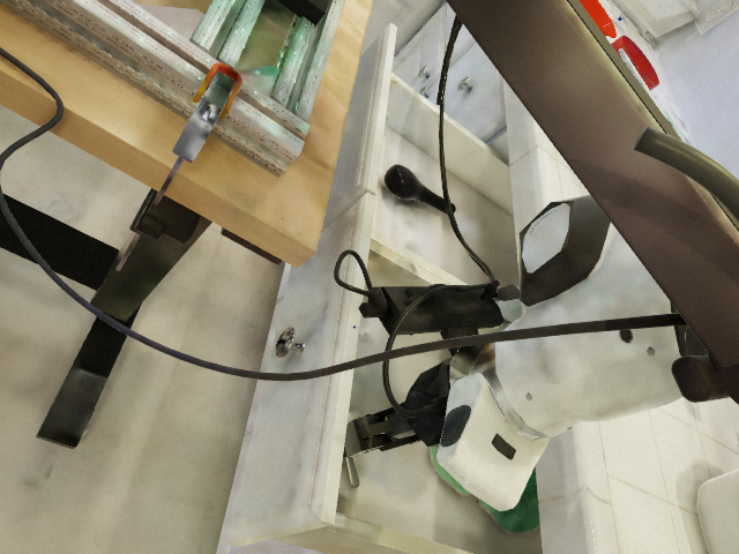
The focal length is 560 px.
What's the distance to point x=534, y=215 from the camera position, in mm?
approximately 715 mm
What's the distance to point x=293, y=426 from the camera position, in mm?
approximately 474 mm
What's the distance to point x=427, y=103 from the camera position, in mm?
approximately 864 mm
What's the distance to point x=297, y=58 from the camera position, in mm?
approximately 503 mm
What's the distance to point x=401, y=330 from the camera position, in mm?
approximately 422 mm
What's the distance to point x=570, y=49 from the camera position, in mm?
approximately 151 mm
For this image, is point x=28, y=384 less than 2600 mm away from the camera?
yes
